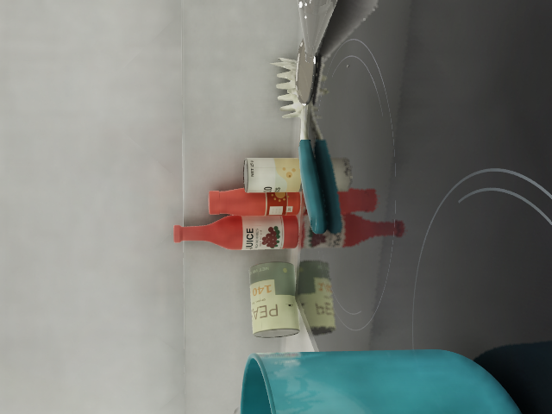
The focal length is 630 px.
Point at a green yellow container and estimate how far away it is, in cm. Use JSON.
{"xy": [272, 295], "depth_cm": 54.6}
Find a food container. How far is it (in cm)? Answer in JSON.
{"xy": [285, 171], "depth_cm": 52.0}
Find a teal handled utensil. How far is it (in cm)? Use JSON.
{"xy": [314, 215], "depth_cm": 43.3}
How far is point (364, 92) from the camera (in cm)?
34.9
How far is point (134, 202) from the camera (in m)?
0.570
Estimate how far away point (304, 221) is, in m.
0.507
